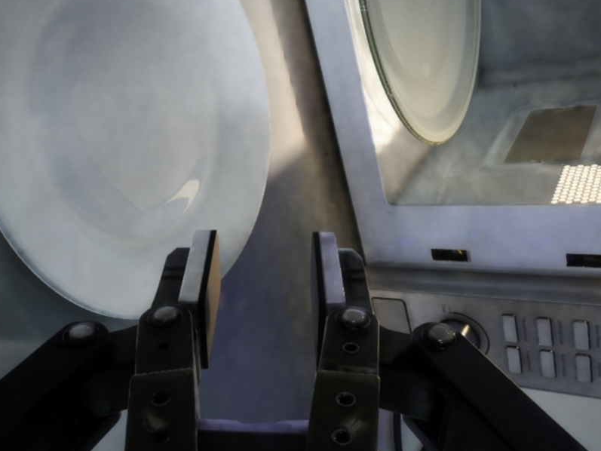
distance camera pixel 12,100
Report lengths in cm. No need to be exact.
24 cm
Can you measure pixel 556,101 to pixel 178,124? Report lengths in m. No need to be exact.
0.38 m
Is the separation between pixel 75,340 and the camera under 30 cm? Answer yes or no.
yes
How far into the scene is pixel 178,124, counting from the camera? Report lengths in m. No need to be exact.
0.32 m
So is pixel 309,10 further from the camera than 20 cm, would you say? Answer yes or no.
yes
